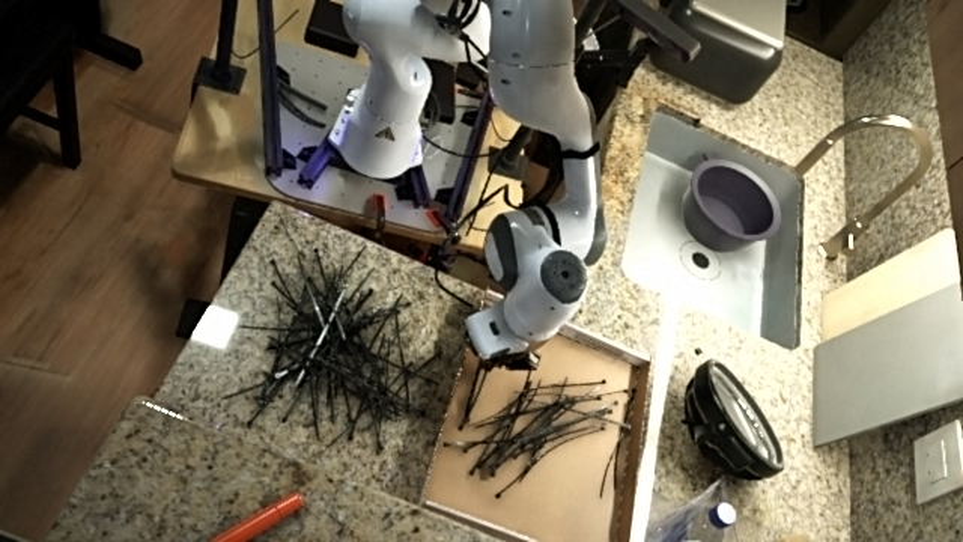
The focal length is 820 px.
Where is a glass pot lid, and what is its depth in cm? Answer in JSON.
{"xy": [747, 429], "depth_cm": 147.5}
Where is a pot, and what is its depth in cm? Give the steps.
Location: (751, 214)
Endpoints: (687, 188), (776, 232)
Size in pixels = sqrt((776 - 687)^2 + (232 - 188)^2) = 99 px
Physical size ≈ 22.6 cm
Depth = focal length * physical size / size in pixels = 820 * 22.6 / 99 = 187.2 cm
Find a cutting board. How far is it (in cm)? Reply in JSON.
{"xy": [903, 362], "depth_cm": 144.7}
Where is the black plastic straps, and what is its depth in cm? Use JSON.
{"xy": [330, 322], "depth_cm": 132.5}
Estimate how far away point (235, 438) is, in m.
1.086
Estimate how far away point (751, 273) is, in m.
1.960
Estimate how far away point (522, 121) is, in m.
1.062
